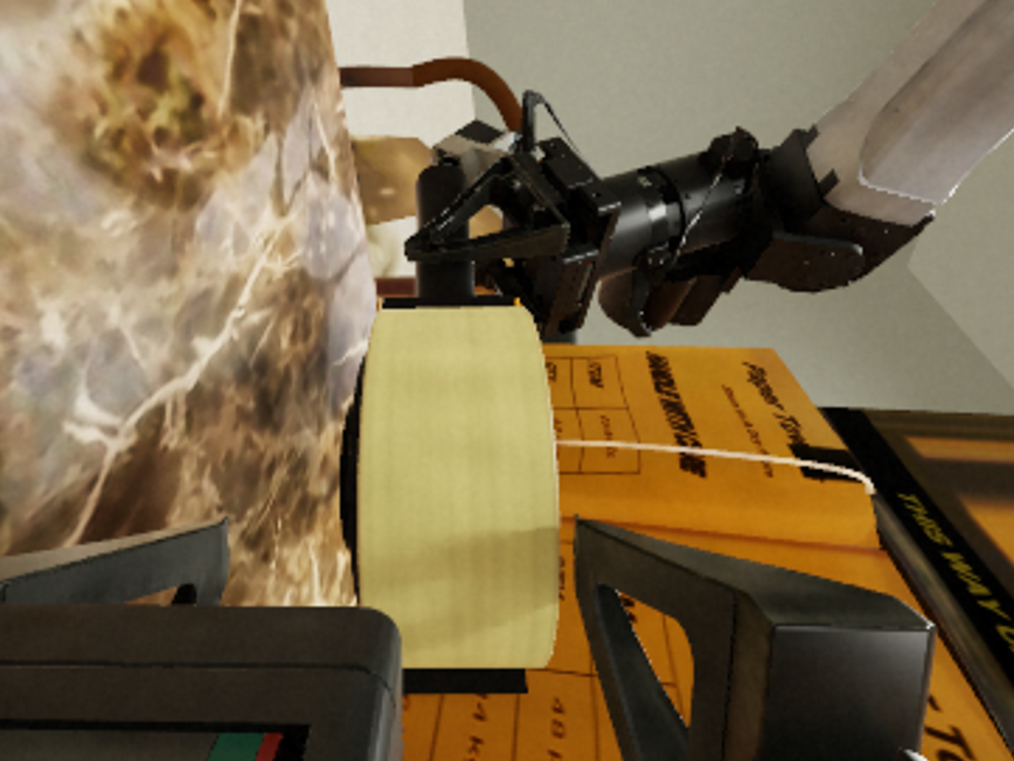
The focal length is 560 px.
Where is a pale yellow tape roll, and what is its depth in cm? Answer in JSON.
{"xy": [453, 484], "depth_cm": 13.4}
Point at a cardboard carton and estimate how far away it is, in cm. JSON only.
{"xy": [672, 456], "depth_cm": 96.9}
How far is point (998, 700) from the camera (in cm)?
62.4
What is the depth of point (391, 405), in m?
0.142
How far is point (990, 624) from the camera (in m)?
0.692
